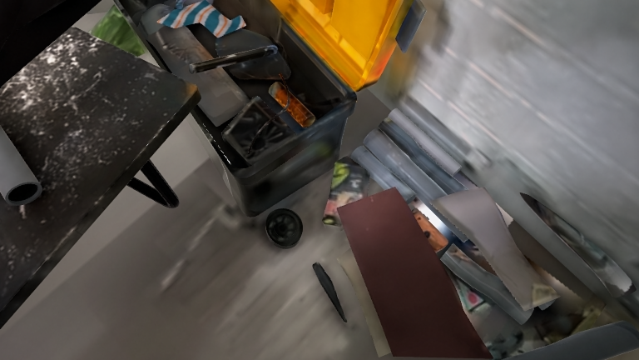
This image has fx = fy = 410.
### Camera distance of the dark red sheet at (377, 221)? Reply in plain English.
The dark red sheet at (377, 221) has a depth from the camera of 57.1 cm.

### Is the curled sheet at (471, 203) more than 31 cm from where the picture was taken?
yes

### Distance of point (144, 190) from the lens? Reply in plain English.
From the viewpoint of this photo, point (144, 190) is 60.6 cm away.

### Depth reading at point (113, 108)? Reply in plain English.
Seen from the camera, point (113, 108) lies at a depth of 39.8 cm.

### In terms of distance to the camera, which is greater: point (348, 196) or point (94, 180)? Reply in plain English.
Between point (348, 196) and point (94, 180), the one lying at greater depth is point (348, 196).

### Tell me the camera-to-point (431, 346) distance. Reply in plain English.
From the lens, point (431, 346) is about 52.4 cm away.

